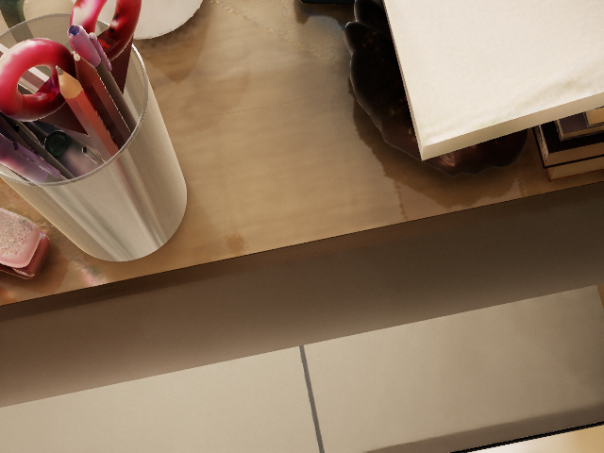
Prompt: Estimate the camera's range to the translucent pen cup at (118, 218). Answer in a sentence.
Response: From the lens, the translucent pen cup at (118, 218) is about 0.457 metres away.

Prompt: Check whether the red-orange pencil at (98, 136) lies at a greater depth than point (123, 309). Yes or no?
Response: No

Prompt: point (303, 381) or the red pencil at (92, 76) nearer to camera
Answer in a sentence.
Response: Comparing how far point (303, 381) and the red pencil at (92, 76) are from the camera, the nearer is the red pencil at (92, 76).

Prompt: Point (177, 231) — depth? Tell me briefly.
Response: Looking through the camera, point (177, 231) is about 0.521 metres away.

